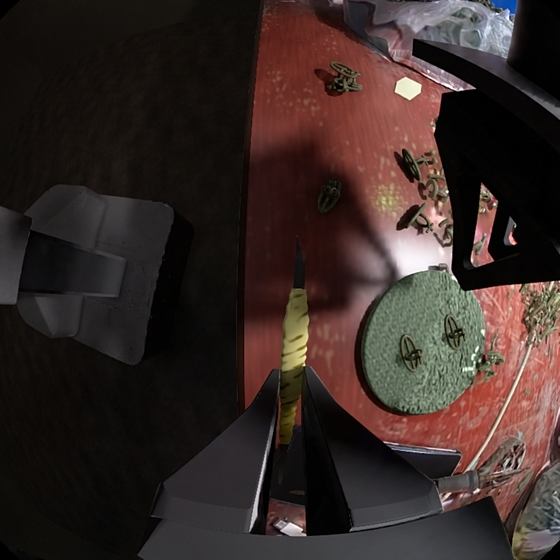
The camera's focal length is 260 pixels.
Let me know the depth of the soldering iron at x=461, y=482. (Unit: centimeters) about 14.0 centimeters
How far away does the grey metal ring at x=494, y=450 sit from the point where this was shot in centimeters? about 15.7 centimeters
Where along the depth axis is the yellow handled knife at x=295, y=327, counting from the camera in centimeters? about 10.1 centimeters
